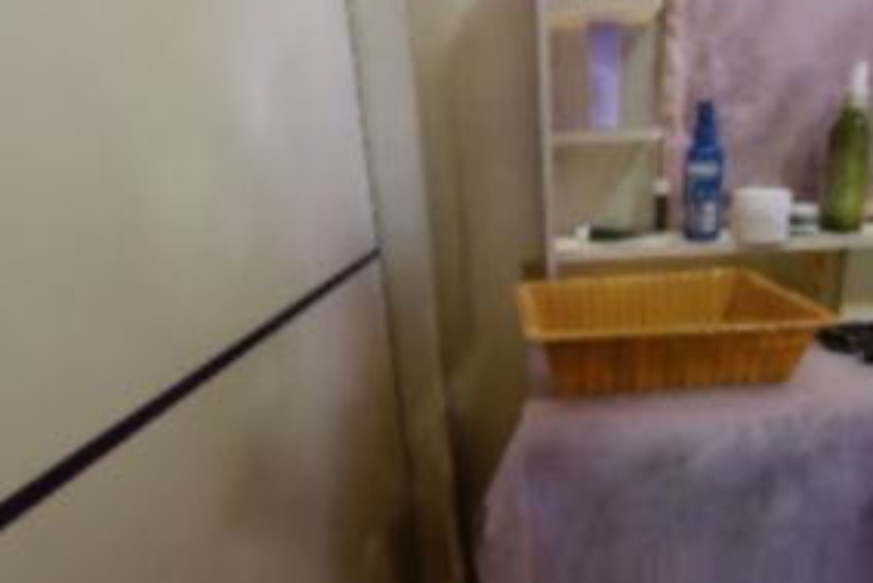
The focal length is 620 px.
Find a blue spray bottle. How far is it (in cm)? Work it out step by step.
Pixel: (704, 226)
Endpoints: (701, 240), (706, 124)
Apparent size = sqrt((706 - 701)^2 + (240 - 124)^2) = 116 px
Actual size: about 12.5 cm
Depth = focal length * actual size / apparent size = 620 * 12.5 / 116 = 66.8 cm
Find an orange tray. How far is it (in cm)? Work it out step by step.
Pixel: (738, 340)
Endpoints: (540, 339), (841, 320)
Apparent size = sqrt((841 - 540)^2 + (339 - 320)^2) = 302 px
Actual size: about 25.1 cm
Depth = focal length * actual size / apparent size = 620 * 25.1 / 302 = 51.5 cm
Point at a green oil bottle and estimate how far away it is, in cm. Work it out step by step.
Pixel: (846, 128)
Endpoints: (839, 233), (856, 86)
Apparent size = sqrt((856 - 839)^2 + (233 - 86)^2) = 148 px
Actual size: about 15.5 cm
Depth = focal length * actual size / apparent size = 620 * 15.5 / 148 = 64.9 cm
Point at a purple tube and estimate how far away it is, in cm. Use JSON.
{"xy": [599, 53], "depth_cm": 67.5}
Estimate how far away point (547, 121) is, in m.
0.666
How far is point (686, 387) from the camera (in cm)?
55.5
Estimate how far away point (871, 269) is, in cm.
80.3
